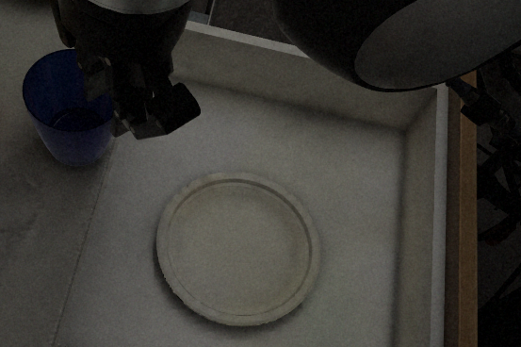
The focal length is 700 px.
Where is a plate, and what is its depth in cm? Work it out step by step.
Location: (263, 254)
Edges: (156, 248), (320, 248)
Size in pixels = 320 - 156 = 164 px
Physical size ≈ 17.6 cm
Depth = focal length * physical size / size in pixels = 700 * 17.6 / 164 = 75.1 cm
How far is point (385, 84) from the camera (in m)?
0.258
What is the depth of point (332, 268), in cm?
76.8
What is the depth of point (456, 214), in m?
0.685
